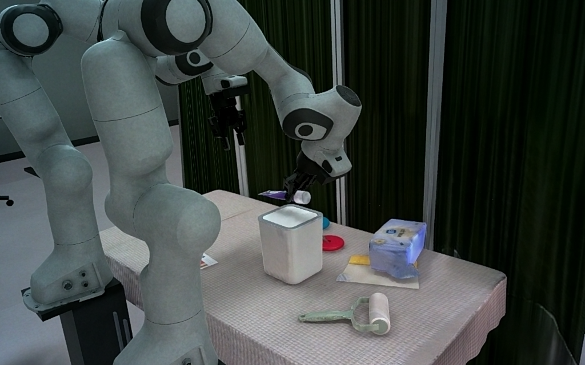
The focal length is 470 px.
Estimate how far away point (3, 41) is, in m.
1.02
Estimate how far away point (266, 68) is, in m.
1.02
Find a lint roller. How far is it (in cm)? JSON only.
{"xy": [383, 324], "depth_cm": 101.4}
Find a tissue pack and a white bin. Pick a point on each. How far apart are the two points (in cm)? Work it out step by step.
Tissue pack: pixel (387, 250), depth ≈ 125.1 cm
White bin: pixel (295, 258), depth ≈ 121.3 cm
Gap across the image ≈ 24.5 cm
Depth gap = 125.1 - 121.3 = 3.8 cm
Total distance = √(gap across the image² + depth gap²) = √(24.5² + 3.8²) = 24.8 cm
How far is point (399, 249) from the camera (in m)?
1.24
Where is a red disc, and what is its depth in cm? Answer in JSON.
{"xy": [340, 242], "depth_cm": 144.0}
